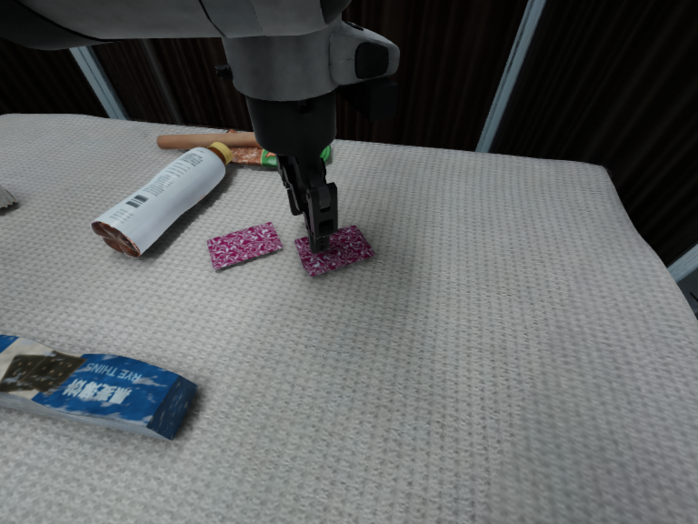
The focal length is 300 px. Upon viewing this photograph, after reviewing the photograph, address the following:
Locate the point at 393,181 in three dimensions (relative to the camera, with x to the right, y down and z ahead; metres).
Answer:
(0.072, -0.129, 0.486)

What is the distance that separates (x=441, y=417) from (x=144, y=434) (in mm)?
245

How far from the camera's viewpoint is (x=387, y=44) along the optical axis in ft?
0.76

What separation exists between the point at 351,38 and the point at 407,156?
13.02 inches

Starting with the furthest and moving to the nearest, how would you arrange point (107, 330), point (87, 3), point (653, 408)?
1. point (107, 330)
2. point (653, 408)
3. point (87, 3)

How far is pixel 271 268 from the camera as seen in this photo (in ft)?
1.22

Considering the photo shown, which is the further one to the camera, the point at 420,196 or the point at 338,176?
the point at 338,176

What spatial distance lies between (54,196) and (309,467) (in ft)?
1.76

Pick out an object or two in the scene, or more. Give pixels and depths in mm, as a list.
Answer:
- playing card (345, 245): 387 mm
- white bottle (145, 220): 361 mm
- blue food package (75, 398): 223 mm
- pink playing cards (234, 246): 387 mm

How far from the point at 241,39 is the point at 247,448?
298 mm

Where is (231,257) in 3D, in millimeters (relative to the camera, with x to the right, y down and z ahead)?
(-145, -5, 374)

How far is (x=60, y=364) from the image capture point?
0.793ft

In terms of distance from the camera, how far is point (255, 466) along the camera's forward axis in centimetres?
23.6

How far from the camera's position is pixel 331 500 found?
0.731 ft

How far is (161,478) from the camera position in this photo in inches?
9.11

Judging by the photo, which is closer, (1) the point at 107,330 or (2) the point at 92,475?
(2) the point at 92,475

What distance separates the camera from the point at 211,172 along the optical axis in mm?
438

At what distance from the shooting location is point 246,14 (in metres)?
0.12
